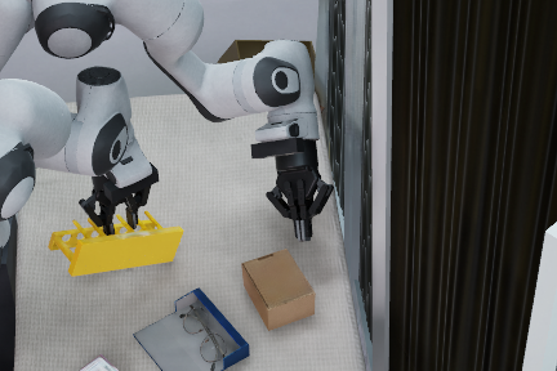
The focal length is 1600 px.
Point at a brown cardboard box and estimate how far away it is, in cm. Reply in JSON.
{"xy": [292, 300], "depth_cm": 273.2}
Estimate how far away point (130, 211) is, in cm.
277.3
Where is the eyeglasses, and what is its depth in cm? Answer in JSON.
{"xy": [212, 342], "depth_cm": 272.0}
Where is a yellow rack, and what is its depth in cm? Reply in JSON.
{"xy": [120, 247], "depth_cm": 275.6}
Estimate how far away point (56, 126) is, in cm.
226.5
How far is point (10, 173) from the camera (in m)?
2.120
